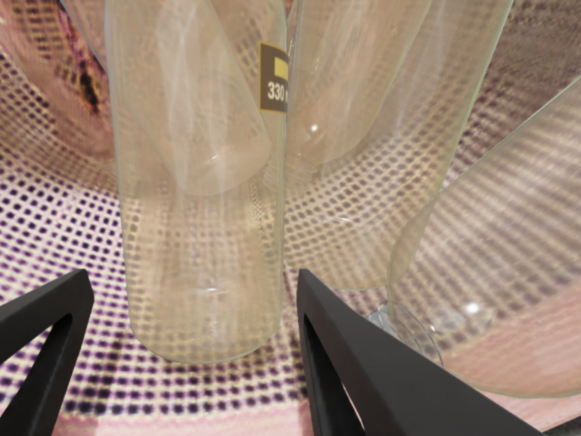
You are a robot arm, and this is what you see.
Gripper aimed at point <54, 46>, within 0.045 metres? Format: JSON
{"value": false}
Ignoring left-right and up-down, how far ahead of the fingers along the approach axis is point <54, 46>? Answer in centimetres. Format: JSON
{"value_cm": 13.3}
